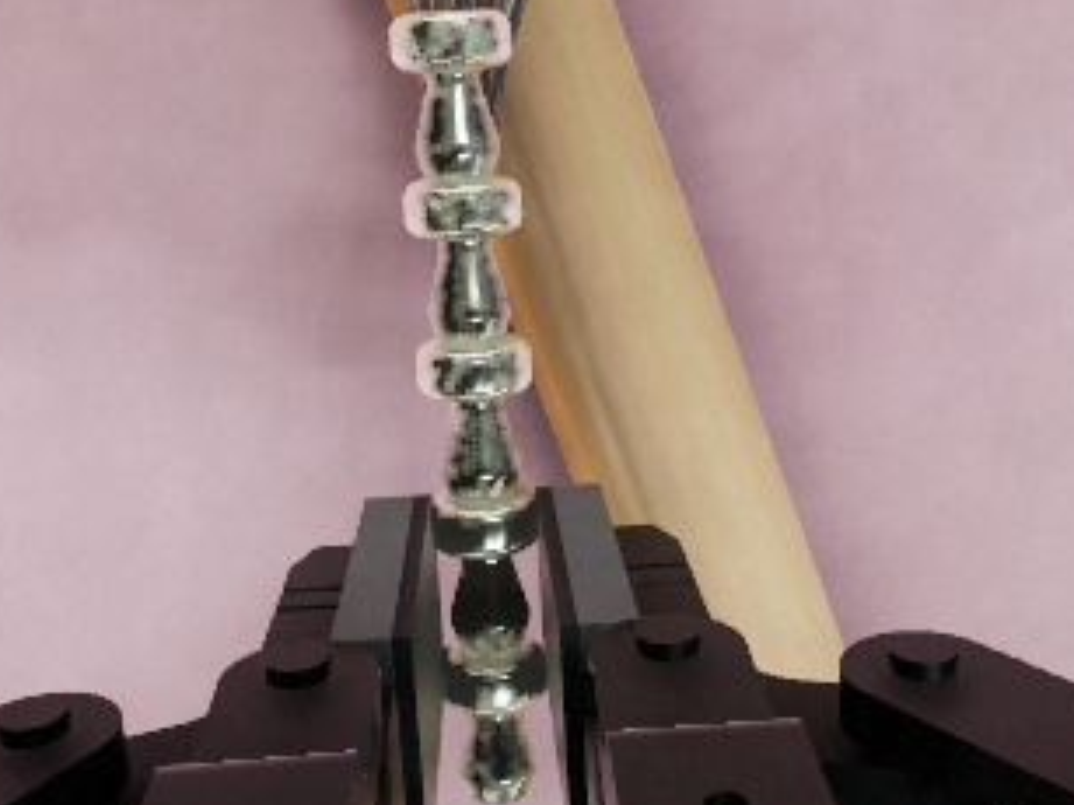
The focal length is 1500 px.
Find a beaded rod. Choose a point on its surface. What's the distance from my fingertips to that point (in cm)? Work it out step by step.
Where the fingertips would meet: at (489, 605), depth ≈ 15.2 cm
Beaded rod: at (491, 502), depth ≈ 15.1 cm
Forward = object depth - fingertip depth = 15.1 - 15.2 = -0.1 cm
Right of the fingertips ≈ 0.0 cm
Down from the fingertips ≈ -1.1 cm
Straight-line distance = sqrt(forward^2 + right^2 + down^2) = sqrt((-0.1)^2 + 0.0^2 + (-1.1)^2) = 1.1 cm
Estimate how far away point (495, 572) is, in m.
0.15
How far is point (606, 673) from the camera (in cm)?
11.0
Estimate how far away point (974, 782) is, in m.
0.10
